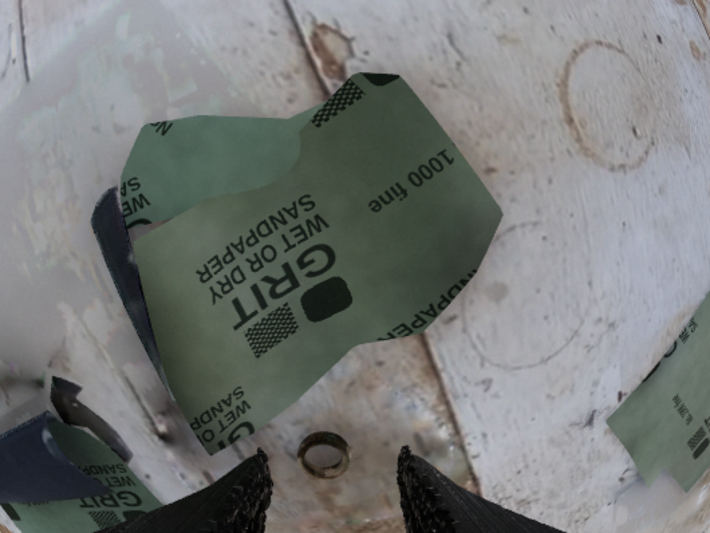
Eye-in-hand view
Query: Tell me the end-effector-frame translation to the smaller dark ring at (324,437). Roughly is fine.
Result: Relative to the gripper's fingertips, the smaller dark ring at (324,437) is positioned 0 cm to the left, 0 cm up and 2 cm forward.
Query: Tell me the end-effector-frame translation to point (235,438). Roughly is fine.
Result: Relative to the gripper's fingertips, point (235,438) is positioned 3 cm to the left, 0 cm up and 1 cm forward.
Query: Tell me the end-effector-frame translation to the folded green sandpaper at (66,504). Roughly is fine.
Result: Relative to the gripper's fingertips, the folded green sandpaper at (66,504) is positioned 14 cm to the left, 7 cm down and 2 cm forward.
